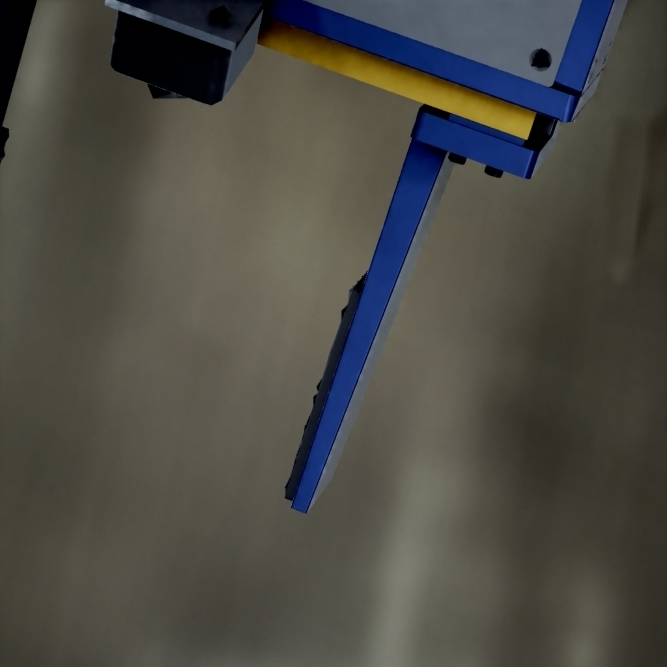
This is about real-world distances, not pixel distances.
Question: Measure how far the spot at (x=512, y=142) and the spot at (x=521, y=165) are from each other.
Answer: 0.5 centimetres.

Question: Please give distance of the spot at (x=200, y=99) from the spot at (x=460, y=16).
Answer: 5.5 centimetres.

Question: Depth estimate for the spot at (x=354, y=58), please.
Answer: 52.0 centimetres.

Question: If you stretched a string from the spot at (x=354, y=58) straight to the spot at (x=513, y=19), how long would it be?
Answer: 3.5 centimetres.

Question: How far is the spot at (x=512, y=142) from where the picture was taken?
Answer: 51.7 centimetres.

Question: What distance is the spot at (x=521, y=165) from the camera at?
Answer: 51.7 centimetres.

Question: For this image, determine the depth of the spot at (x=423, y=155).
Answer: 52.6 centimetres.

